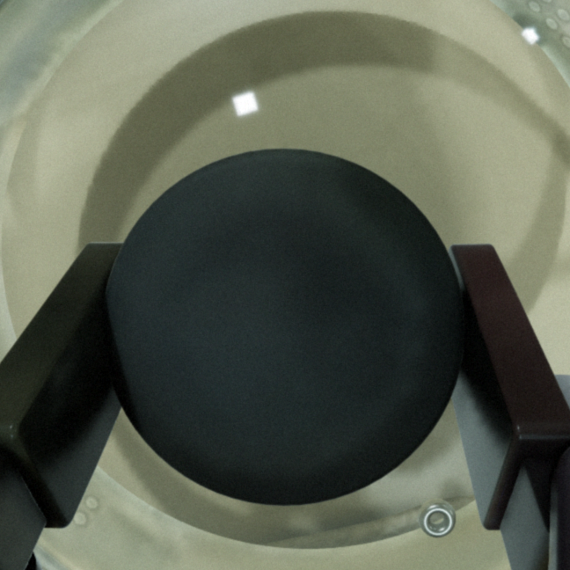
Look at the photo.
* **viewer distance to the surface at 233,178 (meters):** 0.07
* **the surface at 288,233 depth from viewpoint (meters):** 0.07
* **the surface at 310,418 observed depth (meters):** 0.08
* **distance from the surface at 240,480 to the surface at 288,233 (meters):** 0.04
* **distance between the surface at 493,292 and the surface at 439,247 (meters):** 0.01
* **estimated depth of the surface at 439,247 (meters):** 0.07
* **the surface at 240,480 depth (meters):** 0.08
